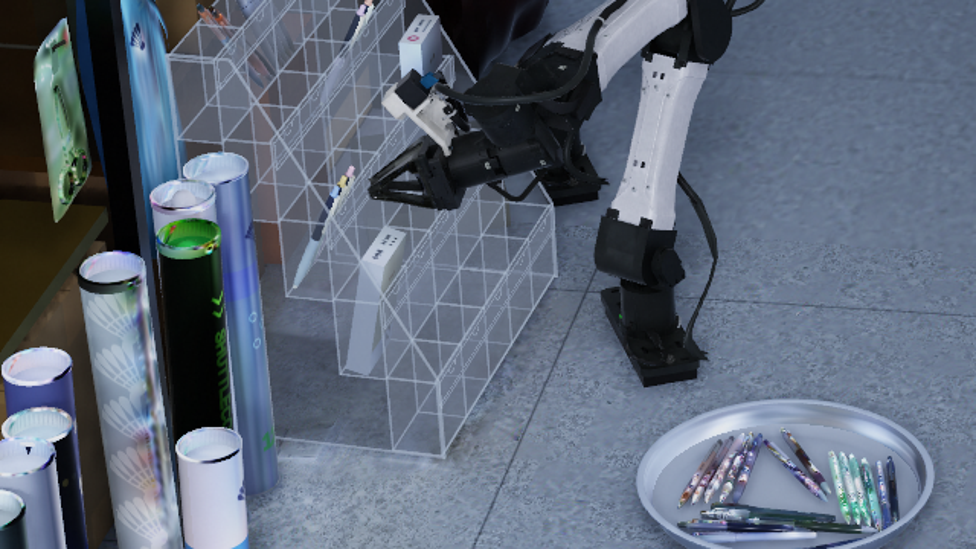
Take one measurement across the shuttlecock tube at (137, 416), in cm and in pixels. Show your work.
True span ≈ 6.7 cm
Edges: (99, 422), (164, 413)
Apparent span = √((164 − 99)² + (422 − 413)²) = 66 px
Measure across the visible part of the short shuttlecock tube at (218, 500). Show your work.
True span ≈ 6.5 cm
Edges: (181, 503), (245, 498)
Apparent span = √((245 − 181)² + (503 − 498)²) = 64 px
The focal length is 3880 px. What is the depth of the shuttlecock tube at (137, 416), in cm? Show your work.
Depth = focal length × true span / apparent span = 3880 × 6.7 / 66 = 393.9 cm
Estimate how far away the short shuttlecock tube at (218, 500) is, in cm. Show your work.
Depth = focal length × true span / apparent span = 3880 × 6.5 / 64 = 394.1 cm
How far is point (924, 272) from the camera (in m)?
4.612
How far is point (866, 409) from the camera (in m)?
4.346
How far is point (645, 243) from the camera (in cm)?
438.1
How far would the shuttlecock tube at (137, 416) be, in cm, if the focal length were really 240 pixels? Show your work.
Depth = focal length × true span / apparent span = 240 × 6.7 / 66 = 24.4 cm
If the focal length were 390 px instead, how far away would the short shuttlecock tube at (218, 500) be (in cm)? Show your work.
Depth = focal length × true span / apparent span = 390 × 6.5 / 64 = 39.6 cm
